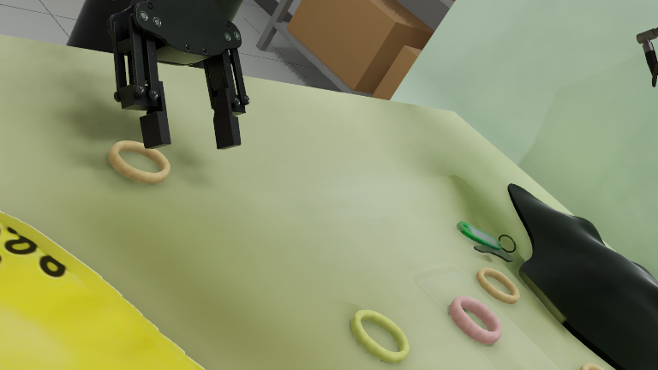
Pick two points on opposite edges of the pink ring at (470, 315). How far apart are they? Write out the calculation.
Actual size: about 4.1 cm
Edge pixels: (454, 298), (496, 341)
Size in pixels = sqrt((496 - 454)^2 + (341 - 298)^2) = 60 px
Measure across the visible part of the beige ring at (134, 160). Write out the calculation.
Actual size: about 3.8 cm
Edge pixels: (110, 149), (167, 175)
Size in pixels = sqrt((167 - 110)^2 + (175 - 149)^2) = 63 px
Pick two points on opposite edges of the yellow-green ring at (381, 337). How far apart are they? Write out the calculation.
Actual size: about 4.0 cm
Edge pixels: (353, 315), (406, 357)
Size in pixels = sqrt((406 - 353)^2 + (357 - 315)^2) = 68 px
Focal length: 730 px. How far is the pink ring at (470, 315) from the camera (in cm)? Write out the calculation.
Distance = focal length * actual size / size in pixels = 730 * 4.1 / 60 = 49.9 cm
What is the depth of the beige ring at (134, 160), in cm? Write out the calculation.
Distance = focal length * actual size / size in pixels = 730 * 3.8 / 63 = 44.0 cm
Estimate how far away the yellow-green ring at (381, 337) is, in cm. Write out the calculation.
Distance = focal length * actual size / size in pixels = 730 * 4.0 / 68 = 42.9 cm
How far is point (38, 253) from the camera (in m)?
0.337
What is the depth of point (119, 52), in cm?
42.2
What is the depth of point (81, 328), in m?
0.316
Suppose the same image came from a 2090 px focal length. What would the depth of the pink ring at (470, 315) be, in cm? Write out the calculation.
Distance = focal length * actual size / size in pixels = 2090 * 4.1 / 60 = 142.8 cm
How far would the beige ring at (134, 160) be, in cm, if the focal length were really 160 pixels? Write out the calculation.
Distance = focal length * actual size / size in pixels = 160 * 3.8 / 63 = 9.7 cm
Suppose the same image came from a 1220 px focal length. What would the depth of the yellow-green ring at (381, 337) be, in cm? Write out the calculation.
Distance = focal length * actual size / size in pixels = 1220 * 4.0 / 68 = 71.8 cm
